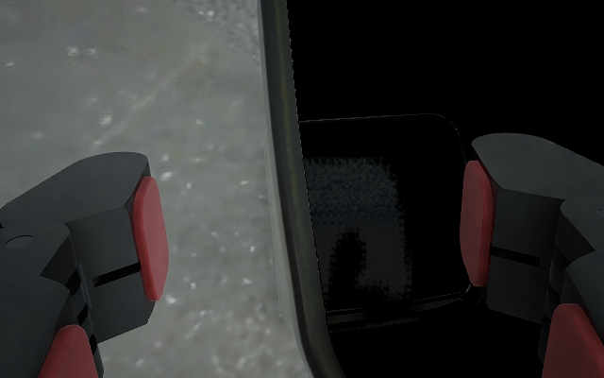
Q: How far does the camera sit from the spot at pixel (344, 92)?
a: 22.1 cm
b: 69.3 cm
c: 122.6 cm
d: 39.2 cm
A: d
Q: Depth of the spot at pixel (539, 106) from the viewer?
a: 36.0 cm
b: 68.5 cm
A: a
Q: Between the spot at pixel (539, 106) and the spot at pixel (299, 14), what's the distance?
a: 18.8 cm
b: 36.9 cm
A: a
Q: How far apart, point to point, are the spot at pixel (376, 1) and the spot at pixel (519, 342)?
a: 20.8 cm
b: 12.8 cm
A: a
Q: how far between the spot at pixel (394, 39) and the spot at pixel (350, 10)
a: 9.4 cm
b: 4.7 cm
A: b
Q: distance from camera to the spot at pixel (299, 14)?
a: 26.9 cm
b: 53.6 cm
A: a
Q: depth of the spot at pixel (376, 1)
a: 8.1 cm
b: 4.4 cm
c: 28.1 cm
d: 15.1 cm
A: c
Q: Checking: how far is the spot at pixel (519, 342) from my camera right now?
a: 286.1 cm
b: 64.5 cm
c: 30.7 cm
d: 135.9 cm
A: c
